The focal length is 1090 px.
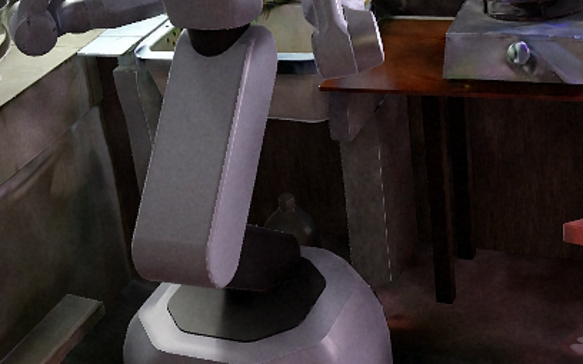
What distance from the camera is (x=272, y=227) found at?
8.821ft

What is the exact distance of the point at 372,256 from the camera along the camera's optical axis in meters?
2.735

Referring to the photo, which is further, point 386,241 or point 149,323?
point 386,241

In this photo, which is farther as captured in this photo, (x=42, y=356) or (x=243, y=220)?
(x=42, y=356)

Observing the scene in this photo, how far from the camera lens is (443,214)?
2557 mm

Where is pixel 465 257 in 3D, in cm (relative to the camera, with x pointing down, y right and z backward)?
(19.6, 44.8, -283.8)

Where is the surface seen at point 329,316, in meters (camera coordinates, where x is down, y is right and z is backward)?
(0.272, 0.076, -2.211)

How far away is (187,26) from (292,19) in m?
0.689

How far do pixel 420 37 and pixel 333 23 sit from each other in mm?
736

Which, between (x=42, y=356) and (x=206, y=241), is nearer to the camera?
(x=206, y=241)

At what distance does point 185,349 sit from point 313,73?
65.7 cm

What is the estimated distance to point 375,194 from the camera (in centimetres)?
264.0

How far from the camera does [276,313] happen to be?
222.7 centimetres

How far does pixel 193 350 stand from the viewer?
216.5 cm

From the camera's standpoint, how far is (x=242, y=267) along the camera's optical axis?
2127mm

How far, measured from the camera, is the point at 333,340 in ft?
7.112

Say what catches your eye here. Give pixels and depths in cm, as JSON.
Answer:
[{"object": "gas stove", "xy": [493, 53], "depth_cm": 215.2}]

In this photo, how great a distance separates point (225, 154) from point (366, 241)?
32.06 inches
